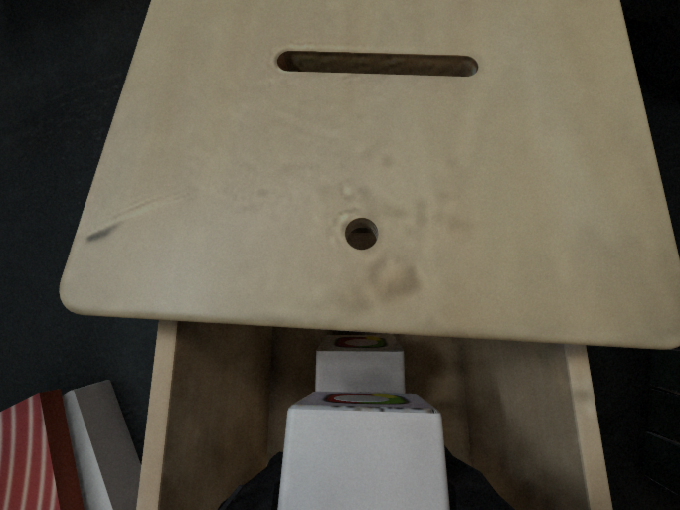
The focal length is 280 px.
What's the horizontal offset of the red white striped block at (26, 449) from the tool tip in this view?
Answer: 15.0 centimetres left
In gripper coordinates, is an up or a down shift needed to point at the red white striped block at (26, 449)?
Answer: down
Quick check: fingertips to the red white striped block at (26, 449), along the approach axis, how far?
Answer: 3.7 centimetres
